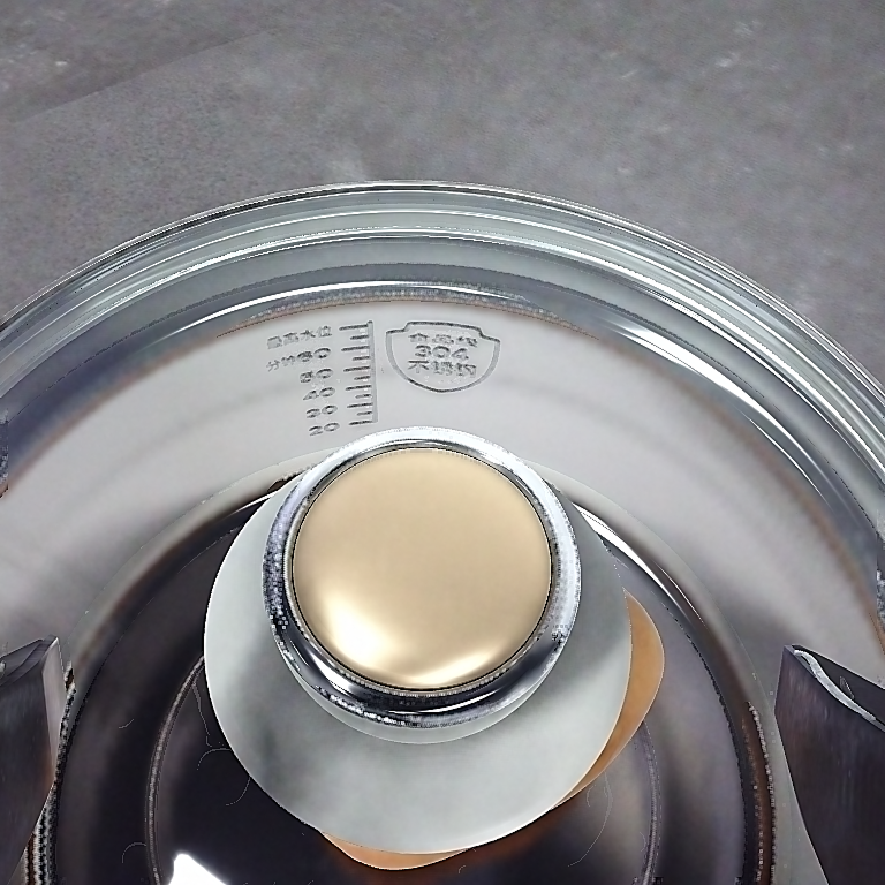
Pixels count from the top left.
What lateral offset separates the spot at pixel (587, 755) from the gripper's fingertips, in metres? right: 0.025
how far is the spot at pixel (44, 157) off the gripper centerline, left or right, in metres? left: 0.159
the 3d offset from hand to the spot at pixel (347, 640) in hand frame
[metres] left: 0.010 / up: 0.001 / forward: 0.008
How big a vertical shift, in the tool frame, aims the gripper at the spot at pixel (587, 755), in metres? down: 0.027
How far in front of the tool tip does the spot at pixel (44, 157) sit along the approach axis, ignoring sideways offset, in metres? 0.335
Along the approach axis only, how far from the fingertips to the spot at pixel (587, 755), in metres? 0.021
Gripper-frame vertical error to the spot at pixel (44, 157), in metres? up: 0.043
